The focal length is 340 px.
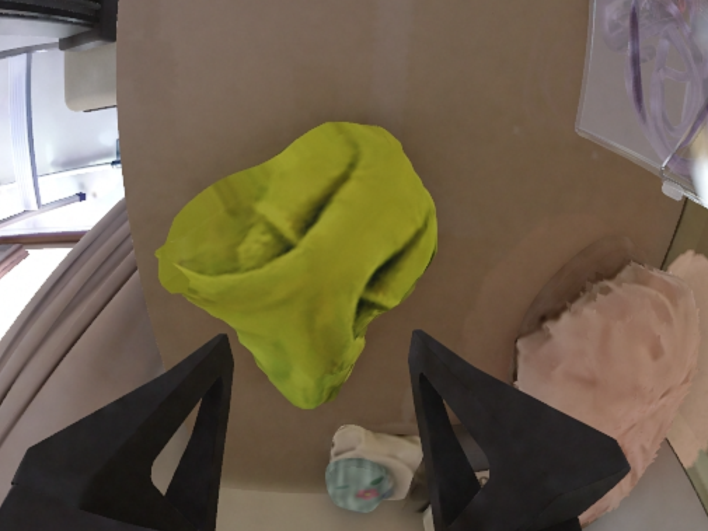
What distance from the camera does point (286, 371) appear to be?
0.174 meters

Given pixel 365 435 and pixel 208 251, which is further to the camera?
pixel 365 435

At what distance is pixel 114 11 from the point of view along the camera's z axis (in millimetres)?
486

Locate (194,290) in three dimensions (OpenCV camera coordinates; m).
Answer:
(-0.070, 0.010, 0.138)

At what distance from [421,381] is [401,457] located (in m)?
0.210

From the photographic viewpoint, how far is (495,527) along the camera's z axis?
0.159ft

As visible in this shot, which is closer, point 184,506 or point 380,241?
point 184,506

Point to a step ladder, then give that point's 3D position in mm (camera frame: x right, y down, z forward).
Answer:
[23,132], at (-888, -390, 569)

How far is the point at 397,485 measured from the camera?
277mm

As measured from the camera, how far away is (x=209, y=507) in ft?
0.241

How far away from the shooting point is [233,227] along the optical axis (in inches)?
4.88

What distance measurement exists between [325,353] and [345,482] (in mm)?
171

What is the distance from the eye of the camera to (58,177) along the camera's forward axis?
797mm

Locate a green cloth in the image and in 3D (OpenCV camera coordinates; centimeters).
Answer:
[303, 307], at (-2.3, 1.9, 15.6)

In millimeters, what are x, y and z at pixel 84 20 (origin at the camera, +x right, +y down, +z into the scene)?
(-513, -503, 401)

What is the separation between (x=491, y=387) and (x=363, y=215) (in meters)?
0.093

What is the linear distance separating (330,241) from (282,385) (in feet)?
0.308

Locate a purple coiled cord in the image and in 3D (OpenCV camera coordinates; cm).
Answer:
[635, 62], at (12.9, -9.4, 9.9)

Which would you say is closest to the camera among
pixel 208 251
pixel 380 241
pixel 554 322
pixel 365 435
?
pixel 208 251

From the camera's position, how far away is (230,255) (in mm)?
129
